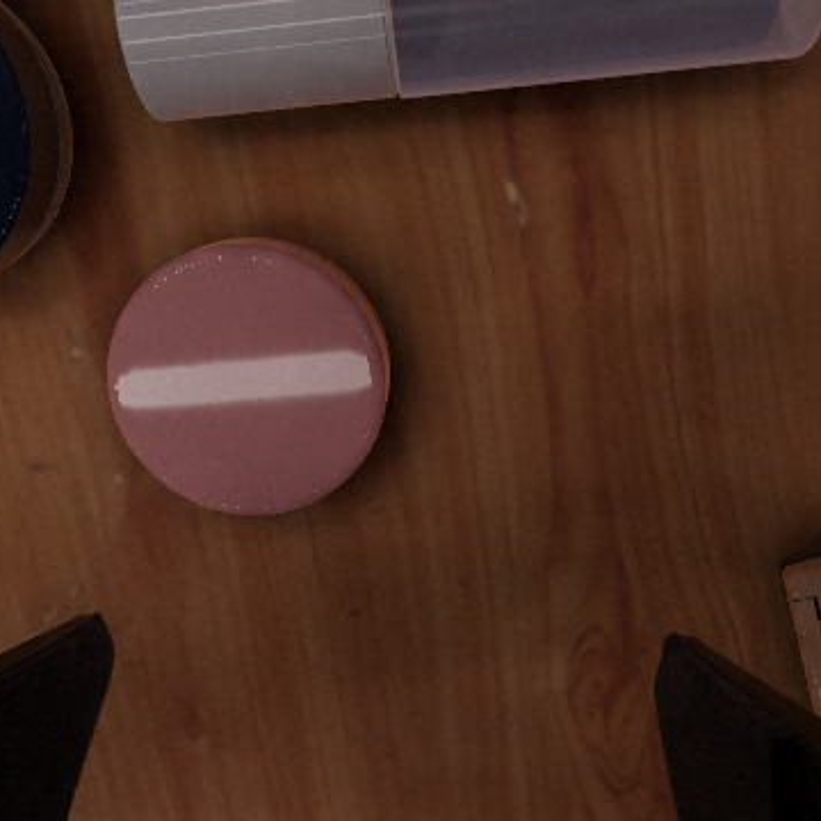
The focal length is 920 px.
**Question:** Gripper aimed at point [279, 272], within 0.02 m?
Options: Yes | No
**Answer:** No

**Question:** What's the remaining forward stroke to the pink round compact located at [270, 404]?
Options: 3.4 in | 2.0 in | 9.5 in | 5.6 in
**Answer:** 2.0 in

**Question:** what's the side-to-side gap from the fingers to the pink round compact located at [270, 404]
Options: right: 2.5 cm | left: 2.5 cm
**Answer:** left: 2.5 cm

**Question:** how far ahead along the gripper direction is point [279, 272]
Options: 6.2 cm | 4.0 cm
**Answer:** 6.2 cm

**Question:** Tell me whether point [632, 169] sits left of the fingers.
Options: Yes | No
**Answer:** No

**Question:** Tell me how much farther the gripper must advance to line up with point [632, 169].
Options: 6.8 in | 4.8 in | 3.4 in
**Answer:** 3.4 in

